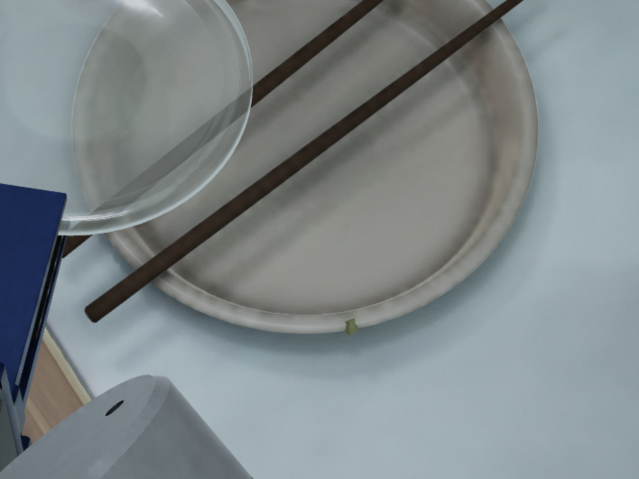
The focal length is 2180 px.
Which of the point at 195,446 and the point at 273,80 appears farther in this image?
the point at 273,80

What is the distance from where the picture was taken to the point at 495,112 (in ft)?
3.052

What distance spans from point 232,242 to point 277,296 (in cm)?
3.1

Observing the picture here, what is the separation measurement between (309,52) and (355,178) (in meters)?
0.057

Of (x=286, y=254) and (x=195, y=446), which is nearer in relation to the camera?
(x=195, y=446)

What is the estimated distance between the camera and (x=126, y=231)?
0.884 m

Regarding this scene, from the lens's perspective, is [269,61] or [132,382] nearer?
[132,382]

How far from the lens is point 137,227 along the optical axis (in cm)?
90.9

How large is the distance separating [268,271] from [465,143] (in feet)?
0.339

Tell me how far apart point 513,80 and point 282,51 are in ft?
0.346

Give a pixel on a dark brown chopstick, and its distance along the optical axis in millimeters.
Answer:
(207, 232), 874 millimeters

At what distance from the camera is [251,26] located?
957 millimetres

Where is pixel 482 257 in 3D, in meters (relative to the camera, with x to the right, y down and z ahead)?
(0.066, 0.007, 0.878)

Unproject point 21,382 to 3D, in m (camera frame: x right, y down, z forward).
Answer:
(-0.103, 0.049, 0.753)

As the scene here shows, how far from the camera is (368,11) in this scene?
924 mm

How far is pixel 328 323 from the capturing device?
86.4 centimetres

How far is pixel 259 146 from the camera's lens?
931 millimetres

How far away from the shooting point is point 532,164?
89.6 centimetres
